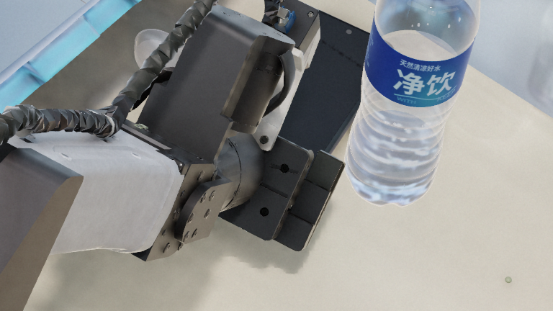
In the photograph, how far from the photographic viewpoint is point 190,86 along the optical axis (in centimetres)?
89.7

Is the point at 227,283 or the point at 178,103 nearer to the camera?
the point at 178,103

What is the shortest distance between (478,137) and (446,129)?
0.02 metres

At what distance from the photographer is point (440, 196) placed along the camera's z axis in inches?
44.73

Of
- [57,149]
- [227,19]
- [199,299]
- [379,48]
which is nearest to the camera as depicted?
[57,149]

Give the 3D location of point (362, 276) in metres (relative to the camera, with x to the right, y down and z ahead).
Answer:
(0.059, 0.082, 1.091)

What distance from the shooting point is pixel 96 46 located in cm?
119.0

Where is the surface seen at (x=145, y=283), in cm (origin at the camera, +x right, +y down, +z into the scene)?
(-8.8, 8.5, 107.2)

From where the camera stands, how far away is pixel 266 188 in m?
1.02

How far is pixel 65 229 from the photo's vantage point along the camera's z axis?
0.73m

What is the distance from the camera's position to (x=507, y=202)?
1.14m

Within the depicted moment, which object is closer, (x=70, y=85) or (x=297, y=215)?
(x=297, y=215)

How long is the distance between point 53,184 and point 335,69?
56.6 centimetres

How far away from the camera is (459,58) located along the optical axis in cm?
99.4

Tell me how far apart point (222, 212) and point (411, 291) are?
0.492 feet

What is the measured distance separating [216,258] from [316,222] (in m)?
0.09

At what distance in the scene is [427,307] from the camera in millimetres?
1080
